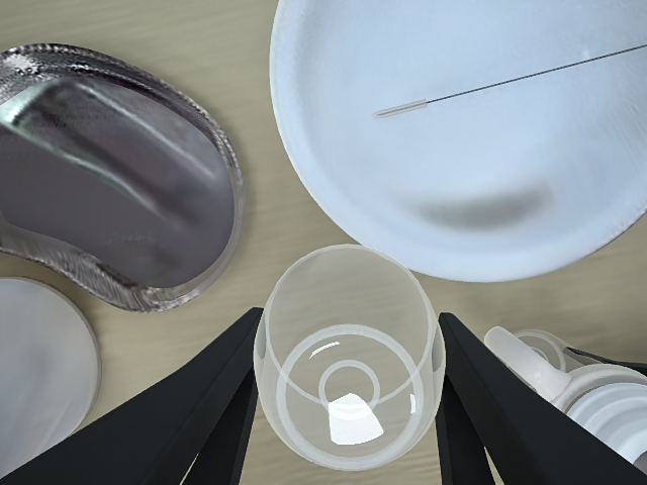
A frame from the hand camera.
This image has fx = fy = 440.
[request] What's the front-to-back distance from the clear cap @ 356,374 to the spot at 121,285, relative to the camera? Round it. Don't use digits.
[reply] Nineteen centimetres
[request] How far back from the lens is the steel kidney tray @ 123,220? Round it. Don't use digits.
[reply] Twenty-seven centimetres
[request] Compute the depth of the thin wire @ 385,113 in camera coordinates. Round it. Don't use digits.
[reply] Twenty-five centimetres
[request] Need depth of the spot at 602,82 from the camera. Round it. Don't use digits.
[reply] Twenty-four centimetres
